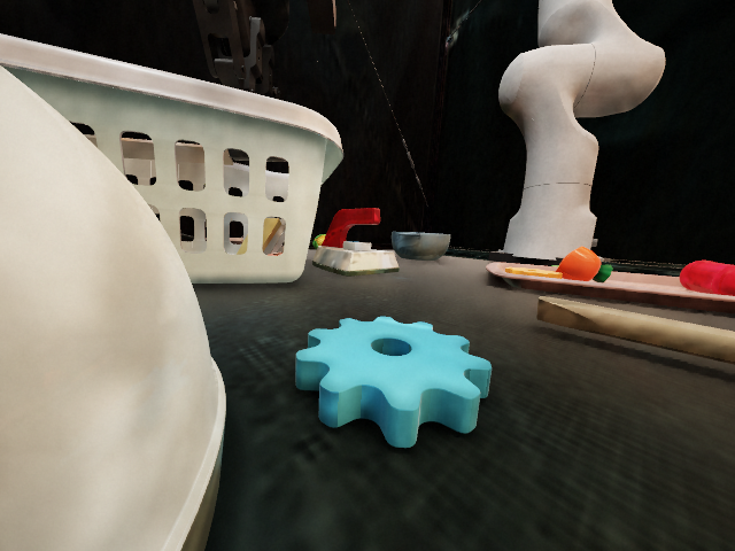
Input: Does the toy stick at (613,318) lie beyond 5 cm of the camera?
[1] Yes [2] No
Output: [1] Yes
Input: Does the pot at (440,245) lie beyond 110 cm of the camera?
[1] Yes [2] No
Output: [2] No
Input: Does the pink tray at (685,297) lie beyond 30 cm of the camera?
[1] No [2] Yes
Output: [1] No
